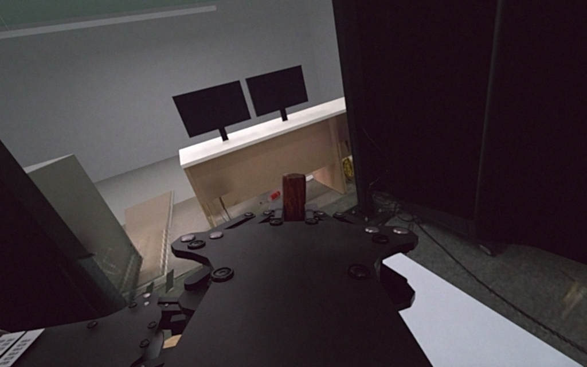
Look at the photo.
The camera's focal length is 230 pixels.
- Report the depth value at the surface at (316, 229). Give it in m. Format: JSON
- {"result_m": 0.093}
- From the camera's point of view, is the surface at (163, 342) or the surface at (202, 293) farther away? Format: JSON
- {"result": "surface at (163, 342)"}
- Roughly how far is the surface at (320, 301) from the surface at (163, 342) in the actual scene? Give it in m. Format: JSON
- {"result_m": 0.193}
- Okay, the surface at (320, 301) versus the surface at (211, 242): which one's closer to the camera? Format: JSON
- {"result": "surface at (320, 301)"}
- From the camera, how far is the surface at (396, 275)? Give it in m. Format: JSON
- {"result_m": 0.094}
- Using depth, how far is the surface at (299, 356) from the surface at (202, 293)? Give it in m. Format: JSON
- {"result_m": 0.066}
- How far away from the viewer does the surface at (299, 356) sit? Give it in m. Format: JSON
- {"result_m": 0.037}
